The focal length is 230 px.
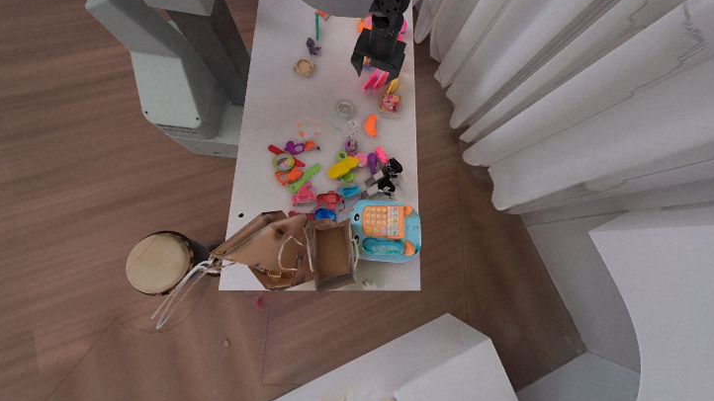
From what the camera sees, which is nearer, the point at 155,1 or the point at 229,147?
the point at 155,1

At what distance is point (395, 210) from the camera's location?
52.3cm

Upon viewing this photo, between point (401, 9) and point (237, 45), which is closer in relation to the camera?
point (401, 9)

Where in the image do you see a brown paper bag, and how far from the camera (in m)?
[253, 236], 0.358 m

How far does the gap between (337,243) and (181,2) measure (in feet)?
2.358

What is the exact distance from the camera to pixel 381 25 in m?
0.428

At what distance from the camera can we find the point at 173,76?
835mm

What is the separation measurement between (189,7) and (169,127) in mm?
496

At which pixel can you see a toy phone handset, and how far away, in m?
(391, 248), 0.496 m

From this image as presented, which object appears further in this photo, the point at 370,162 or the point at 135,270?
the point at 135,270

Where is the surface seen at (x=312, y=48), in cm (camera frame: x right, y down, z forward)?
(-12.6, -43.9, 66.3)

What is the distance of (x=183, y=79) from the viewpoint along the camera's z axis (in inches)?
33.04

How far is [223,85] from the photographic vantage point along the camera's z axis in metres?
0.915

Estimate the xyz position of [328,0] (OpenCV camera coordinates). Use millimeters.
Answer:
(-43, -308, 351)

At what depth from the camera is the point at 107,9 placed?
655 mm

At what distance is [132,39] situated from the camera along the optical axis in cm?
75.0

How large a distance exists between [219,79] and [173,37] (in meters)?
0.166

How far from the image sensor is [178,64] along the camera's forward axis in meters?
0.821

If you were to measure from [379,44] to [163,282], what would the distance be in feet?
3.062
